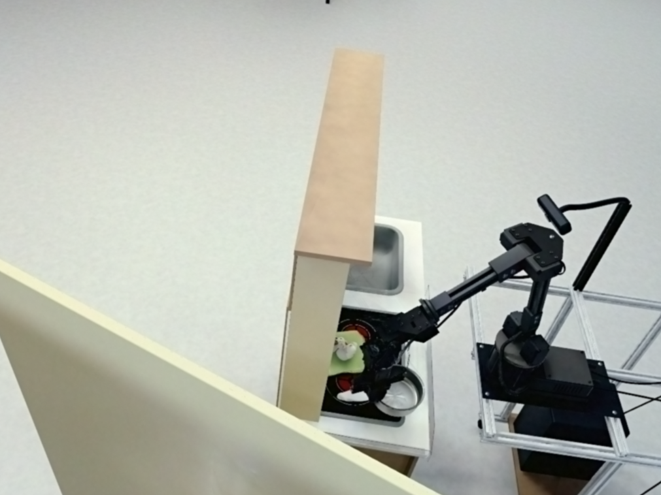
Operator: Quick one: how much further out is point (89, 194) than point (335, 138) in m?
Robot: 1.51 metres
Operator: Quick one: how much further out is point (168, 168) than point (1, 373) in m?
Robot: 0.86 metres
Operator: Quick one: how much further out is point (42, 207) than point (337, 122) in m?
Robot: 1.38 metres
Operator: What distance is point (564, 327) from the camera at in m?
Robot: 2.30 metres
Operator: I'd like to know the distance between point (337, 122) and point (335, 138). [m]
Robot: 0.05 metres
